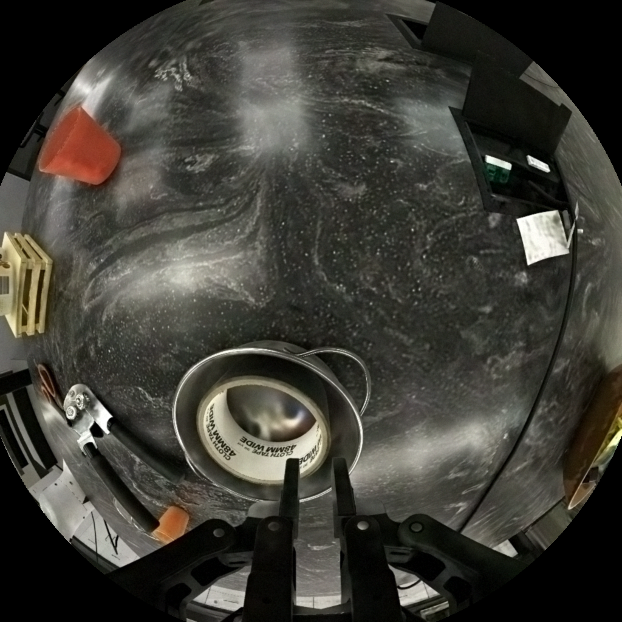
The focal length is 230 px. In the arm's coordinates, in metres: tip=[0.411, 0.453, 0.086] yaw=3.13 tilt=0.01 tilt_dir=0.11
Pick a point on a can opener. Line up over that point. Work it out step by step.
Can opener: at (85, 408)
Going straight down, the gripper lands at: (315, 406)
Gap right in the image: about -0.268 m
Gap up in the image: about -0.038 m
Image right, in the arm's axes = (cos(yaw), sin(yaw)) = (cos(3.13), sin(3.13)) = (-1.000, 0.012)
Image up, in the arm's axes = (-sin(yaw), cos(yaw)) = (-0.012, -1.000)
Move = gap right * image right + gap up * image up = -0.268 * (-1.000, 0.012) + (-0.038) * (-0.012, -1.000) = (0.268, 0.035) m
New position = tip + move = (0.411, 0.453) + (0.268, 0.035) = (0.679, 0.488) m
Length of the move = sqrt(0.268^2 + 0.035^2) = 0.270 m
Lined up before moving (within 0.02 m)? 0.270 >= 0.02, so no
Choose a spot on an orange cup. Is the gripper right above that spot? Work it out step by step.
Orange cup: at (92, 168)
Going straight down, the gripper lands at: (315, 406)
Gap right in the image: about -0.230 m
Gap up in the image: about 0.225 m
Image right, in the arm's axes = (cos(yaw), sin(yaw)) = (cos(3.13), sin(3.13)) = (-1.000, 0.012)
Image up, in the arm's axes = (-sin(yaw), cos(yaw)) = (-0.012, -1.000)
Move = gap right * image right + gap up * image up = -0.230 * (-1.000, 0.012) + 0.225 * (-0.012, -1.000) = (0.227, -0.228) m
New position = tip + move = (0.411, 0.453) + (0.227, -0.228) = (0.638, 0.225) m
Length of the move = sqrt(0.227^2 + (-0.228)^2) = 0.322 m
Lined up (within 0.02 m)? 0.322 >= 0.02, so no
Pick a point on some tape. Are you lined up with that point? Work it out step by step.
Tape: at (269, 457)
Going straight down, the gripper lands at: (315, 406)
Gap right in the image: about -0.036 m
Gap up in the image: about -0.037 m
Image right, in the arm's axes = (cos(yaw), sin(yaw)) = (cos(3.13), sin(3.13)) = (-1.000, 0.012)
Image up, in the arm's axes = (-sin(yaw), cos(yaw)) = (-0.012, -1.000)
Move = gap right * image right + gap up * image up = -0.036 * (-1.000, 0.012) + (-0.037) * (-0.012, -1.000) = (0.036, 0.037) m
New position = tip + move = (0.411, 0.453) + (0.036, 0.037) = (0.447, 0.490) m
Length of the move = sqrt(0.036^2 + 0.037^2) = 0.052 m
Lined up (within 0.02 m)? 0.052 >= 0.02, so no
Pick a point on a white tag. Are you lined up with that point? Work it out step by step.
White tag: at (550, 235)
Going straight down, the gripper lands at: (315, 406)
Gap right in the image: about 0.255 m
Gap up in the image: about 0.160 m
Image right, in the arm's axes = (cos(yaw), sin(yaw)) = (cos(3.13), sin(3.13)) = (-1.000, 0.012)
Image up, in the arm's axes = (-sin(yaw), cos(yaw)) = (-0.012, -1.000)
Move = gap right * image right + gap up * image up = 0.255 * (-1.000, 0.012) + 0.160 * (-0.012, -1.000) = (-0.257, -0.157) m
New position = tip + move = (0.411, 0.453) + (-0.257, -0.157) = (0.154, 0.296) m
Length of the move = sqrt((-0.257)^2 + (-0.157)^2) = 0.301 m
Lined up (within 0.02 m)? 0.301 >= 0.02, so no
